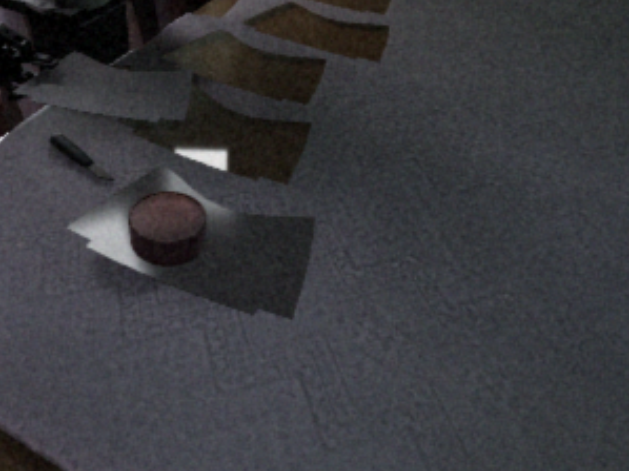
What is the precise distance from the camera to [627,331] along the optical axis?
0.654 metres

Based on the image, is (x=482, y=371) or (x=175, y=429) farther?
(x=482, y=371)

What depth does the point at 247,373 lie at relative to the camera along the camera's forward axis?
53.2 centimetres

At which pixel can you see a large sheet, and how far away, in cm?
(468, 417), 54.2 cm

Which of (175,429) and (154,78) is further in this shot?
(154,78)

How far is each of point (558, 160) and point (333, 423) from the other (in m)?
0.564

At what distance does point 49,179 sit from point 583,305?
65.6 centimetres

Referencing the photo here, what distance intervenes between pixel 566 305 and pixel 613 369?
0.265ft

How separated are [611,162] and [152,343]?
0.711 meters

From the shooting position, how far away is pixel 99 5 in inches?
41.05

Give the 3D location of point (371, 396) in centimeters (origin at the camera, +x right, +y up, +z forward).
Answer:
(4.6, -15.2, 53.9)

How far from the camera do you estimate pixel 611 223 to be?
2.584ft

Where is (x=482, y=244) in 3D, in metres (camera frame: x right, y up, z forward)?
(0.192, -0.013, 0.721)

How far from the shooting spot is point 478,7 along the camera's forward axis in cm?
128.3

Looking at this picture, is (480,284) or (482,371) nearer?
(482,371)

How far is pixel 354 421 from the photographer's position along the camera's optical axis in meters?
0.517

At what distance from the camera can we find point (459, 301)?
0.646 metres

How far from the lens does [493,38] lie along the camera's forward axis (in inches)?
46.08
